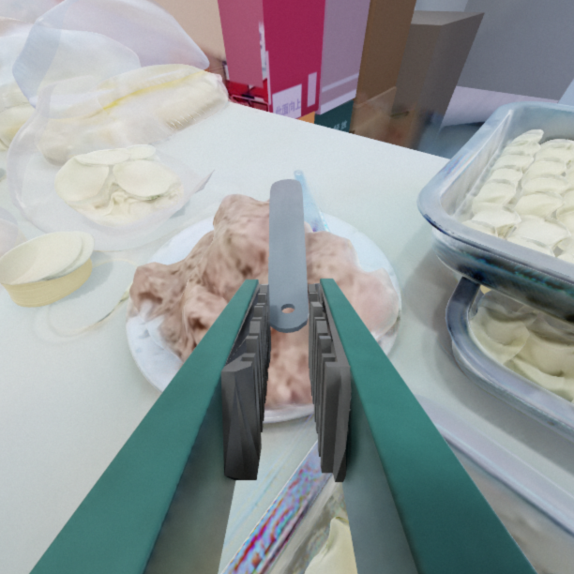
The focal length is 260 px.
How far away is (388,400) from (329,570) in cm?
13.2

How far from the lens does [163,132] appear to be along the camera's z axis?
0.478 m

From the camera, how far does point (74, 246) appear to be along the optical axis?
24.1 cm

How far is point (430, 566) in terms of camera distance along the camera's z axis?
1.8cm

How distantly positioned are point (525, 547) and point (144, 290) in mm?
269

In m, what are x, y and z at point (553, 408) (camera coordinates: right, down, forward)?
(0.135, 0.061, 0.131)

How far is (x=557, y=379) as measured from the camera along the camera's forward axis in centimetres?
15.8

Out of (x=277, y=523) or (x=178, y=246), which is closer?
(x=277, y=523)

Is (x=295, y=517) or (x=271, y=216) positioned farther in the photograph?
(x=271, y=216)

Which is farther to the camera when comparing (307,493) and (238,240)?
(238,240)

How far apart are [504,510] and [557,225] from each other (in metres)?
0.195

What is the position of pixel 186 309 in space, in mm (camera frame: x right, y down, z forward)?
(-65, 14, 166)

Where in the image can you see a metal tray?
(514, 390)

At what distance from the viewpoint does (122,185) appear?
11.14 inches

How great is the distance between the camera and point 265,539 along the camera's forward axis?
9.8 cm

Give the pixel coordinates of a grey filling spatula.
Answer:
[286, 228]

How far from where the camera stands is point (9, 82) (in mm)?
434

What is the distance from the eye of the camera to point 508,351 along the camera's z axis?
0.166 m

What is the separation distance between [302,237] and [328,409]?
93 millimetres

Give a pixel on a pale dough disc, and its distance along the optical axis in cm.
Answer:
(46, 256), 23.3 cm
